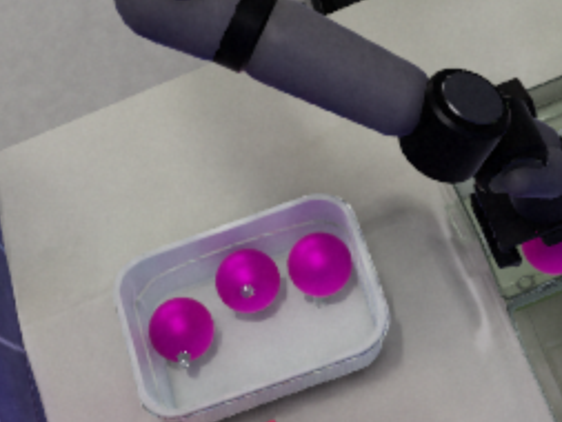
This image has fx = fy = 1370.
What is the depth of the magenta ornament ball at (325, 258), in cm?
121.8
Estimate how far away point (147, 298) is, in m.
1.254
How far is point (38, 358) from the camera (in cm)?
127.2
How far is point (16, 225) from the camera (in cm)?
134.3
